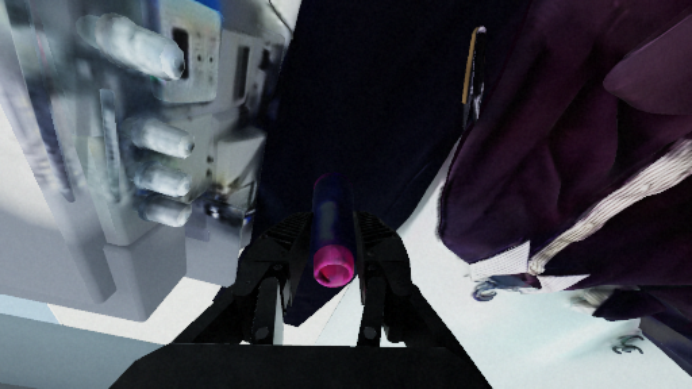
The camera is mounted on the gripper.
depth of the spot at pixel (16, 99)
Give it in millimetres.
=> Around 88 millimetres.
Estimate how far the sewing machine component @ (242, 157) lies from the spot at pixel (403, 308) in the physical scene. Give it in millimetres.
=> 244 millimetres or so.
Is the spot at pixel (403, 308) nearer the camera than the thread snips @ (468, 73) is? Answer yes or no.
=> Yes.
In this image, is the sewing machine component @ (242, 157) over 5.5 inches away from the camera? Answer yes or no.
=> Yes.
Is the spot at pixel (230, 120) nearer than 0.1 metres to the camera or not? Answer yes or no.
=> No.
